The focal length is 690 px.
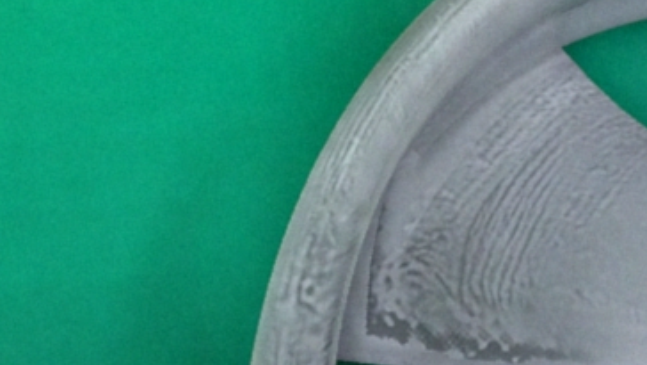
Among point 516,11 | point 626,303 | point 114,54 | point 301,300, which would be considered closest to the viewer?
point 301,300

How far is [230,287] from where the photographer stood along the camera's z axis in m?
0.17

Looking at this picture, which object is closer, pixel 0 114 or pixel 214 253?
pixel 214 253

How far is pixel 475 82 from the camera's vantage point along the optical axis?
0.18 m

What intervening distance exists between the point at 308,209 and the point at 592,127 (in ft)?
0.28

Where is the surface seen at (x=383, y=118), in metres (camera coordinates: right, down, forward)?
(0.011, -0.012, 0.132)

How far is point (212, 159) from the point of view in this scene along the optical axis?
0.600ft

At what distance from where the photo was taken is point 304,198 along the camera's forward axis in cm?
12.6

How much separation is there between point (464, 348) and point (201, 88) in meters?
0.10

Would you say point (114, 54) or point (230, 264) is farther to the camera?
point (114, 54)

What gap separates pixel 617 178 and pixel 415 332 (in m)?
0.06

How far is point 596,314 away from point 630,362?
0.037ft

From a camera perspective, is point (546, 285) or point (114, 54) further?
point (114, 54)

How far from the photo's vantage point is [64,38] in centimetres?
20.3

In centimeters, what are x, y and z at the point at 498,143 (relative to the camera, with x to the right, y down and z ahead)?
(4.3, -0.9, 16.9)

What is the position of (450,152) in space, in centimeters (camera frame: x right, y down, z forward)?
(3.1, -0.7, 16.7)

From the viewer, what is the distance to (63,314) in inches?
6.35

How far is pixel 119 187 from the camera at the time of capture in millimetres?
178

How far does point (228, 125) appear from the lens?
188 millimetres

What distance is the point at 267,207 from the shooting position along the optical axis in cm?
17.6

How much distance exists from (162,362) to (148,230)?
34 millimetres

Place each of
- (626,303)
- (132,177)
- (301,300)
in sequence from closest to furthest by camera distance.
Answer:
(301,300), (626,303), (132,177)

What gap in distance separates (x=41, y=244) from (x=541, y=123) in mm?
128
